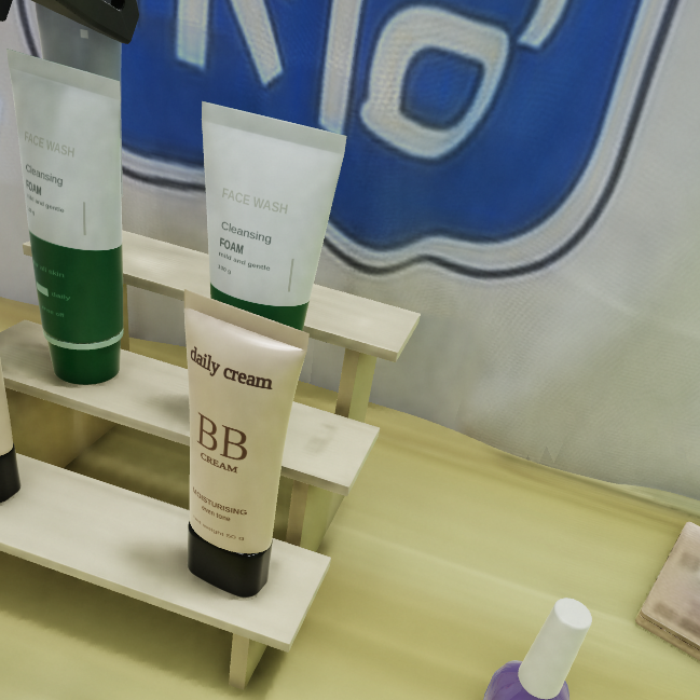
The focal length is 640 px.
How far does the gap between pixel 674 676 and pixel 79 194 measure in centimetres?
34.4

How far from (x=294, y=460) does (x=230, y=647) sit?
90mm

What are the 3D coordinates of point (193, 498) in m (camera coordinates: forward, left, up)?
(0.240, 0.058, -0.056)

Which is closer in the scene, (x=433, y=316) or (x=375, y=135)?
(x=375, y=135)

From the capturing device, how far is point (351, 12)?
34.1cm

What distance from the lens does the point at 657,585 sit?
334 mm

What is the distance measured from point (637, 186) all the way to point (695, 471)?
19.9cm

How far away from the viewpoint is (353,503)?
14.73 inches

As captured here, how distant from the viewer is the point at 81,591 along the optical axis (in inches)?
11.59

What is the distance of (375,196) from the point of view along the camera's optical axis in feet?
1.259

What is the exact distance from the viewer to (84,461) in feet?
1.229

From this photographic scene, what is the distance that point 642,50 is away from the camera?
337 millimetres

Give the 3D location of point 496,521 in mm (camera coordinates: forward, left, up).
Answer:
(377, -89, -105)

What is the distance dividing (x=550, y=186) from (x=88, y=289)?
25.4 cm

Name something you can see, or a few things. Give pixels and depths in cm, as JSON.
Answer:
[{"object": "beige cream tube", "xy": [242, 416], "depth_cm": 21.3}]

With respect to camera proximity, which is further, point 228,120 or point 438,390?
point 438,390

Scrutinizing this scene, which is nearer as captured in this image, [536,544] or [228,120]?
[228,120]

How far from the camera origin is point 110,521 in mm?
281
